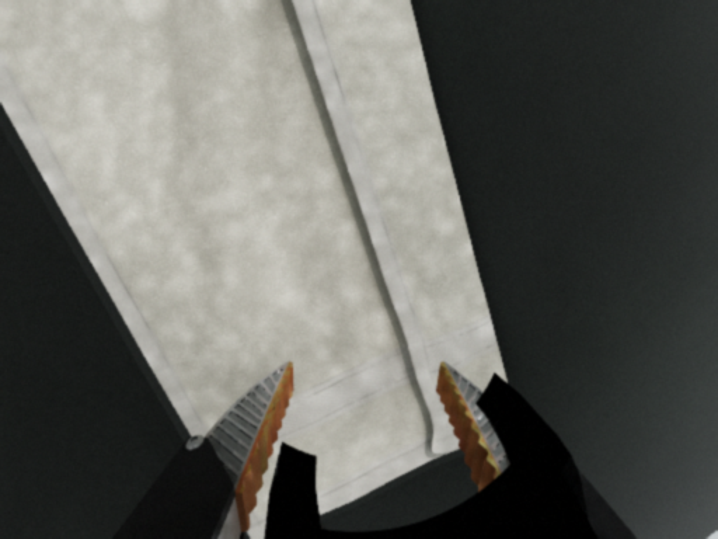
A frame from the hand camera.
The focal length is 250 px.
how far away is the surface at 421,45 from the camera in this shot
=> 148 millimeters
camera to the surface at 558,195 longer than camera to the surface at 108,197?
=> yep
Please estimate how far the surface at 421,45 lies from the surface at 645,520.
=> 449 millimeters
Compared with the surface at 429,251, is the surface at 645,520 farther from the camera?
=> yep
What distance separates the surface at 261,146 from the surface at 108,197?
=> 78 millimeters
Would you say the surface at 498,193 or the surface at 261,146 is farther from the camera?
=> the surface at 498,193
